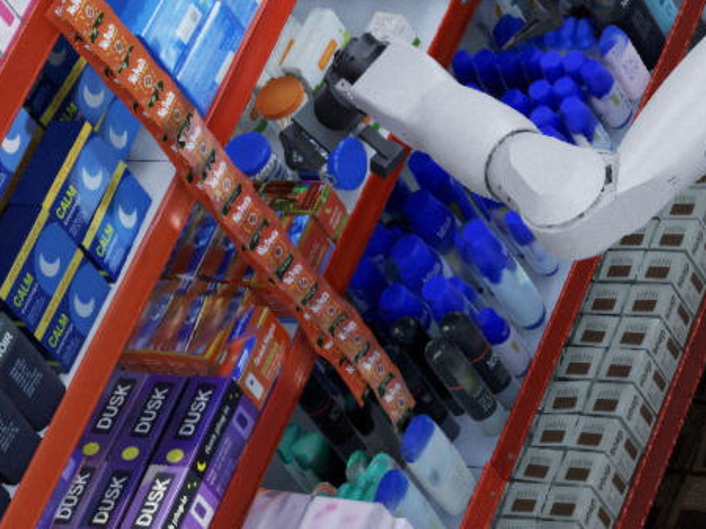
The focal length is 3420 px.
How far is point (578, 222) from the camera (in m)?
3.790
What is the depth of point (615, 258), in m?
4.913
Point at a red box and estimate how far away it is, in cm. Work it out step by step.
Pixel: (261, 352)
Opposite edges: (223, 341), (279, 367)
Size in pixels = √((279 - 223)² + (367 - 341)²) = 62 px
Physical size ≈ 8.0 cm
Distance = focal length · physical size / size in pixels = 3420 · 8.0 / 62 = 441.3 cm
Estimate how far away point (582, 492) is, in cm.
465.4
